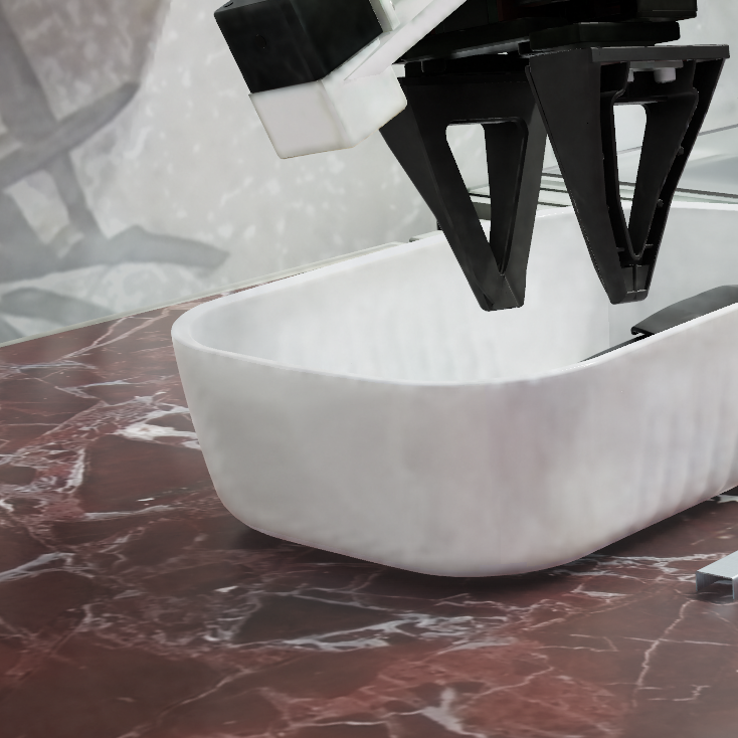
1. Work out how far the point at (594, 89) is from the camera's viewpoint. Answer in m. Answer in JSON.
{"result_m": 0.678}
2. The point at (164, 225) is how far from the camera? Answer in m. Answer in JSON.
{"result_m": 1.197}
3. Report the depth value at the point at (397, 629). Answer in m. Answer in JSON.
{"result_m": 0.672}
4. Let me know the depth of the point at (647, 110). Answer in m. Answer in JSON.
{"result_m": 0.723}
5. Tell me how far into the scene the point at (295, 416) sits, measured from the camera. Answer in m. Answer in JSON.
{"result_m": 0.706}
